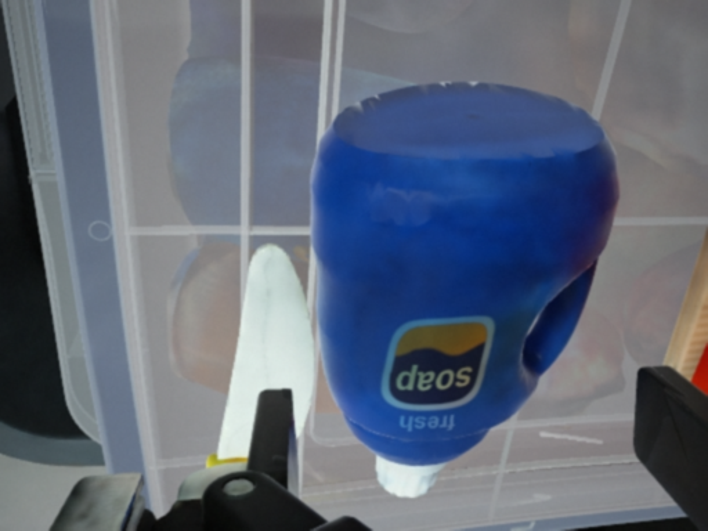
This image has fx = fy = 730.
Pixel column 38, row 354 sits 0.349 metres from the camera.
Pixel column 235, row 396 is at a depth of 0.217 metres.
The range from the camera to pixel column 461, row 429 is 0.190 metres.
Of pixel column 293, row 527 and pixel column 360, row 356, the shallower in depth is pixel column 293, row 527.
Relative to the camera, pixel column 404, row 123 sits at a depth of 0.156 metres.
Pixel column 31, row 358 sits 0.344 metres from the camera.
